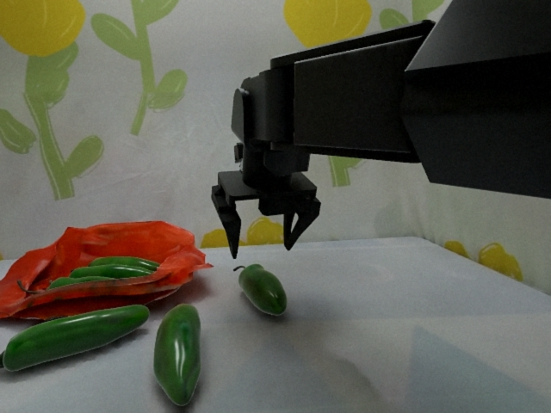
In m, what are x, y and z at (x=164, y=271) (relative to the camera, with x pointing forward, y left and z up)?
(0.431, 0.143, -0.083)

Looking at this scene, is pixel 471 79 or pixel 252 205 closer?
pixel 471 79

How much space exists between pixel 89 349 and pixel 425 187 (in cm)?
68.0

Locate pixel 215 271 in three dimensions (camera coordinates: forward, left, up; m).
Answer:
(0.576, 0.102, -0.111)

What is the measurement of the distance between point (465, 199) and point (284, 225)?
1.229ft

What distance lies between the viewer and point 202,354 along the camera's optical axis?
12.87 inches

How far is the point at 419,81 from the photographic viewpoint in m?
0.161

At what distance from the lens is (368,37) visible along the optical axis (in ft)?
0.676

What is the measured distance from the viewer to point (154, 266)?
0.521 meters

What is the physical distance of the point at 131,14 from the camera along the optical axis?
2.336 ft

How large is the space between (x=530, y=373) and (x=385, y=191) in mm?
515

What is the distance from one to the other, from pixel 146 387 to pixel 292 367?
0.407 ft

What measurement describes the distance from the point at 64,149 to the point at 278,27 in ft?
1.735

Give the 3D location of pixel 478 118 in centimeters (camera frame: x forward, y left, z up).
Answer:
(14.4, -8.7, 3.8)

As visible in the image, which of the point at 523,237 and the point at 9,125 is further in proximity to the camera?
the point at 9,125

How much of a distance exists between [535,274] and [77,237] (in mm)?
701

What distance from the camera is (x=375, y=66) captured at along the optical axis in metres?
0.198

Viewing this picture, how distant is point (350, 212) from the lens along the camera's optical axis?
0.757m

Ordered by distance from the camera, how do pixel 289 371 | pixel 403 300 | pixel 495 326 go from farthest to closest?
pixel 403 300
pixel 495 326
pixel 289 371

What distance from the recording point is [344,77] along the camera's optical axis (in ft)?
0.709

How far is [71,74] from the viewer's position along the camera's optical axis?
2.327 feet

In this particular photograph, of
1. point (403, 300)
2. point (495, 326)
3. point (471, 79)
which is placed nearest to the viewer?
point (471, 79)
